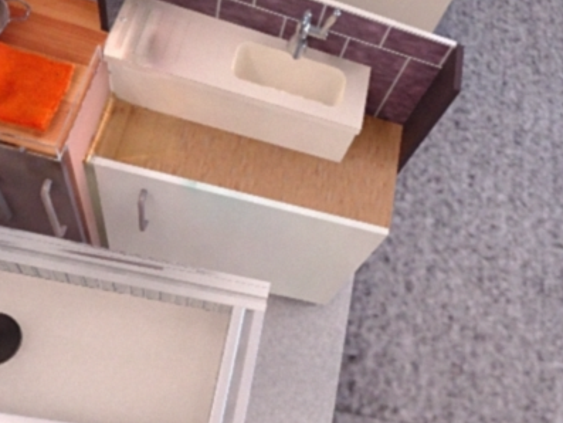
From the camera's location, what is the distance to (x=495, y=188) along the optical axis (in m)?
1.59

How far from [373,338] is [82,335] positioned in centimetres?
76.3

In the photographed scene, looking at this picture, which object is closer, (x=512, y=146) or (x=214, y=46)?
(x=214, y=46)

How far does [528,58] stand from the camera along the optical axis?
181.9 centimetres

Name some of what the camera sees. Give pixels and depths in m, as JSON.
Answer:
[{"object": "orange cloth", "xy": [6, 74], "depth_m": 0.813}]

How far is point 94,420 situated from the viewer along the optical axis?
2.346 feet

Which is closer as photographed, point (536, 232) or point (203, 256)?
point (203, 256)

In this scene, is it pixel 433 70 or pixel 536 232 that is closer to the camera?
pixel 433 70

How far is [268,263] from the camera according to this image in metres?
1.17

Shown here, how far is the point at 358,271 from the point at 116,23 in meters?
0.78

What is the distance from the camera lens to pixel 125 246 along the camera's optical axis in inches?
47.92

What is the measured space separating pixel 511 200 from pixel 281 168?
0.86 metres

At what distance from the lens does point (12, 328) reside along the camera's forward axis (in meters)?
0.73

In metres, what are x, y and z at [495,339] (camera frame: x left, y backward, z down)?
(-0.515, -1.409, 0.310)

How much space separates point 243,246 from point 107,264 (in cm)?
38.9

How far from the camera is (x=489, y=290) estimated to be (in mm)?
1461

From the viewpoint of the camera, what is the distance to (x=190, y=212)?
1023 millimetres

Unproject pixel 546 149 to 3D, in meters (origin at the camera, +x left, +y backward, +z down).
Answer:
(-0.766, -1.683, -0.179)
